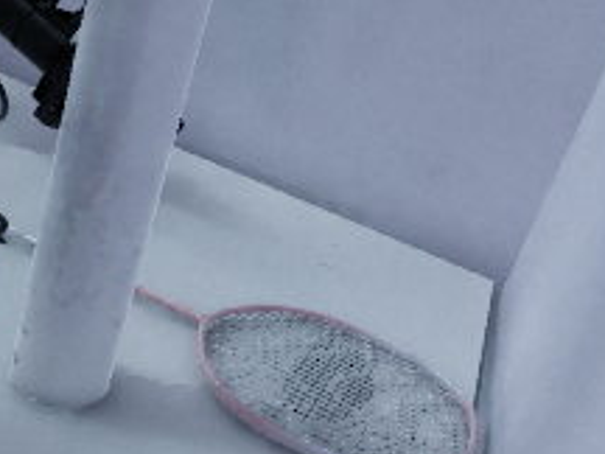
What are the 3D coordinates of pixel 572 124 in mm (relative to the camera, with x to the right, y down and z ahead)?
(312, -117, 947)

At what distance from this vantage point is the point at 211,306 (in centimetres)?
76.0

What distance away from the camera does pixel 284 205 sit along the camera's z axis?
1022 millimetres

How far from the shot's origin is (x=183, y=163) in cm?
104.1

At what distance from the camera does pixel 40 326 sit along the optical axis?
0.56 m

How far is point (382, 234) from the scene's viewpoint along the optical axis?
1057 mm

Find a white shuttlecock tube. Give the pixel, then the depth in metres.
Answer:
(96,225), 0.529 metres

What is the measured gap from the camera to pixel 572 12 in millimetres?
913

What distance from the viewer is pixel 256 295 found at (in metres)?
0.80

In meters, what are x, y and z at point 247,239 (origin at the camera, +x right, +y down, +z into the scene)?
(-0.053, 0.015, 0.908)

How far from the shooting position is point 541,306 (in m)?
0.72
